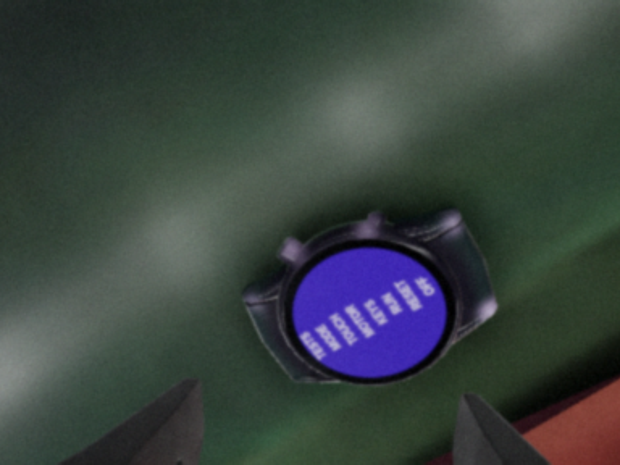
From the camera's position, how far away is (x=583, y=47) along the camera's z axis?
0.123 metres

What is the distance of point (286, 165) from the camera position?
0.140 m

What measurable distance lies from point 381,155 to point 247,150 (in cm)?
2.9

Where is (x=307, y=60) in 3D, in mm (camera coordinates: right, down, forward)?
(0, -35, 129)

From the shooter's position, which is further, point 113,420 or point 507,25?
point 113,420

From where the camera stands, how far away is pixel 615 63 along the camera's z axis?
124 mm

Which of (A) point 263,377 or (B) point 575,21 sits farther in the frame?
(A) point 263,377

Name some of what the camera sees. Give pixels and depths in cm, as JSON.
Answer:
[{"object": "round smartwatch", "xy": [349, 280], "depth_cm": 13.8}]

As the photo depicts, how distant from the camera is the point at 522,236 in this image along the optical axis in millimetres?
142

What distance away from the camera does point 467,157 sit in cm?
13.5

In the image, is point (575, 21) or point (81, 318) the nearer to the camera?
point (575, 21)

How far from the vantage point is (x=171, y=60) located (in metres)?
0.132

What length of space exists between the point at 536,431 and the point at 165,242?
0.102 m

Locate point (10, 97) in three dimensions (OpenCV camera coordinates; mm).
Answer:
(-64, -29, 138)

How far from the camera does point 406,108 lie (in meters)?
0.132

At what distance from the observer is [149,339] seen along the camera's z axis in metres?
0.163

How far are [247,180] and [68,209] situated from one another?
4.3 cm
